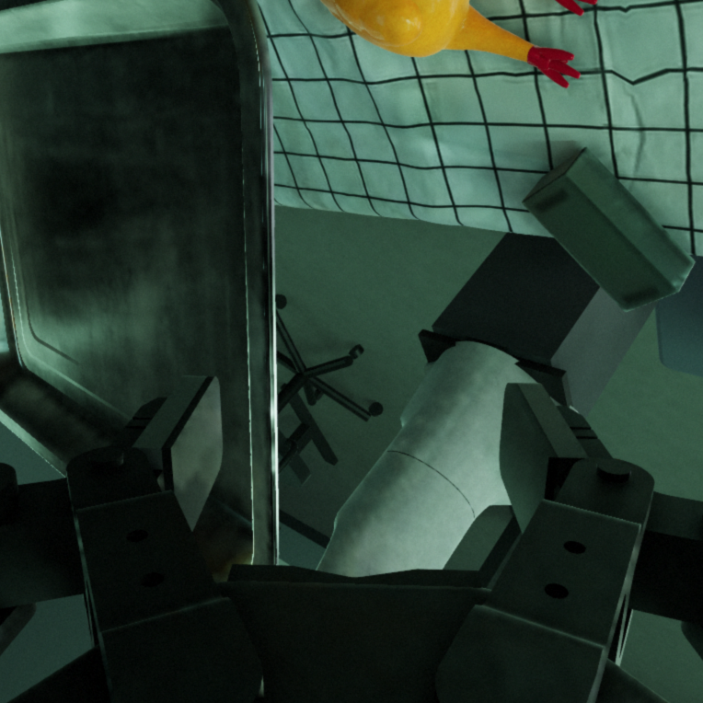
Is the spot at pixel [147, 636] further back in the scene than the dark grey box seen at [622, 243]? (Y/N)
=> N
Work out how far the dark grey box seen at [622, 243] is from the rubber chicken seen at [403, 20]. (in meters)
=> About 0.200 meters.
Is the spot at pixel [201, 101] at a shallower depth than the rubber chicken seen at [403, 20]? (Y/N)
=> Y
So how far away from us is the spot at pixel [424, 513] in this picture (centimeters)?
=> It's about 63.8 centimeters away.
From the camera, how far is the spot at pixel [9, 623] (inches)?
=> I'd say 4.2 inches.
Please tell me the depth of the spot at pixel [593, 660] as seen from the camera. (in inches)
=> About 2.4 inches.
